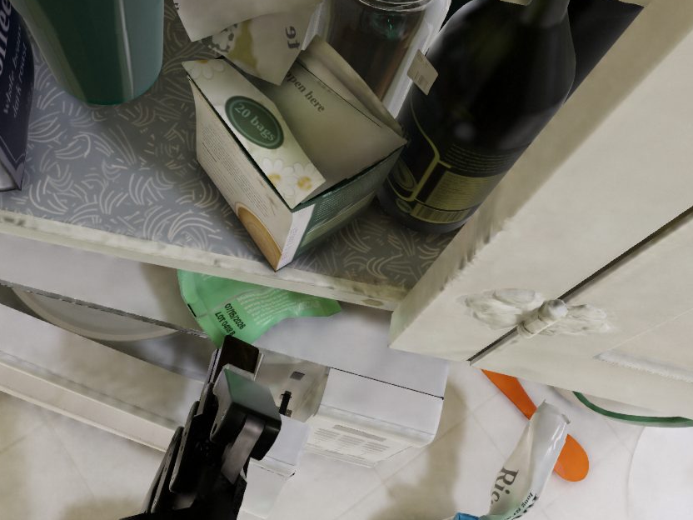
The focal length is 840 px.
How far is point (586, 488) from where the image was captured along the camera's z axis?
81.3 centimetres

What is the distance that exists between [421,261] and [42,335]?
24.0cm

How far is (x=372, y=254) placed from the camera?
46.6 centimetres

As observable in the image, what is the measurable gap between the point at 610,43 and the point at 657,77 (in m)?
0.224

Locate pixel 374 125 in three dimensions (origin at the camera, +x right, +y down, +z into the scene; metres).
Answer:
(0.013, -0.061, 0.375)

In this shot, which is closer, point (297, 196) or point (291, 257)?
point (297, 196)

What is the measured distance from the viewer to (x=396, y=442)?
590 mm

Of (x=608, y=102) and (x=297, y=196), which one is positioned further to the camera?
(x=297, y=196)

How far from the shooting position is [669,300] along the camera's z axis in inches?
12.64

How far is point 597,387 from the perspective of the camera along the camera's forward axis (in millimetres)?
462

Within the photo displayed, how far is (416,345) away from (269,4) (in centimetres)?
19.9

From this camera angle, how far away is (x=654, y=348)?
0.401 m

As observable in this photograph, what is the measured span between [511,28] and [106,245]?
9.83 inches

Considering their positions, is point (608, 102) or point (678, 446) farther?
point (678, 446)

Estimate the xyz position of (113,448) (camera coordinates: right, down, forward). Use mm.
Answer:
(-206, 167, 756)

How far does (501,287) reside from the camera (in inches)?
13.56

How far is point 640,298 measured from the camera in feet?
1.068

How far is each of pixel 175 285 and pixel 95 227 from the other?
0.104m

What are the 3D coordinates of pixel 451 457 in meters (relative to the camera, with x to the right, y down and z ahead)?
(0.099, 0.186, 0.801)

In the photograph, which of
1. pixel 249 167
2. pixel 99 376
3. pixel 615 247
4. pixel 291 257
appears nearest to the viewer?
pixel 615 247

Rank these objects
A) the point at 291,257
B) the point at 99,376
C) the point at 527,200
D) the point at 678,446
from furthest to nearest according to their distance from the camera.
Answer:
the point at 678,446 → the point at 99,376 → the point at 291,257 → the point at 527,200

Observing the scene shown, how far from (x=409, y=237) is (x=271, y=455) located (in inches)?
6.44

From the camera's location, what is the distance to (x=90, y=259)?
54.0 centimetres
